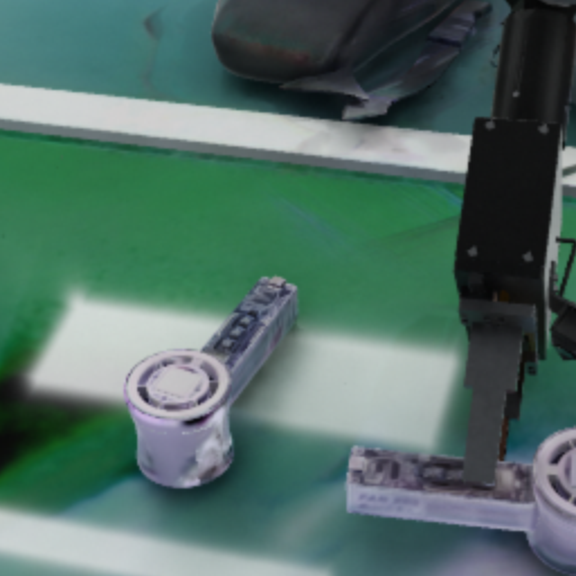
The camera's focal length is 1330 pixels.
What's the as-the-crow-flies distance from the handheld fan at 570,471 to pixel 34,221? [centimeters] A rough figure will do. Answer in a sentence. I'd say 44 centimeters.
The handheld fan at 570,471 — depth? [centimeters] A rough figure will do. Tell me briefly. Looks like 65 centimeters.
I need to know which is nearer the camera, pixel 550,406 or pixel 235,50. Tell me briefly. Pixel 550,406.
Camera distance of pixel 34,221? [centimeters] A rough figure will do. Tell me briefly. Close to 92 centimeters.
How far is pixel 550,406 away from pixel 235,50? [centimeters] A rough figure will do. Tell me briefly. Straight line: 38 centimeters.
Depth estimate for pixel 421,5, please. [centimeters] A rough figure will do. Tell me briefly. About 102 centimeters from the camera.
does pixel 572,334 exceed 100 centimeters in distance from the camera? No.
